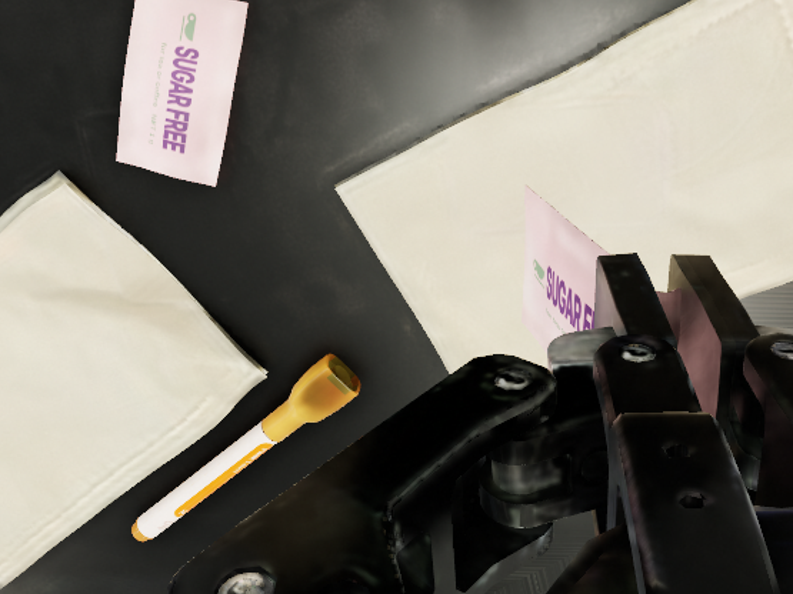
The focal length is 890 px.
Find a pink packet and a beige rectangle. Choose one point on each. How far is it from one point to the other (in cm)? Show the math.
Pink packet: at (205, 54), depth ≈ 28.7 cm
Beige rectangle: at (26, 414), depth ≈ 34.5 cm
Offset across the image ≈ 15.2 cm
Depth offset = 34.5 − 28.7 = 5.8 cm
Straight-line distance = √(offset across the image² + depth offset²) = √(15.2² + 5.8²) = 16.3 cm
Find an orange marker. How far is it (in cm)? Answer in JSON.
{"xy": [236, 456], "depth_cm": 34.3}
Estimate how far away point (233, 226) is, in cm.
31.5
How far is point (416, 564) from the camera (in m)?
0.110
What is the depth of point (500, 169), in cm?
30.3
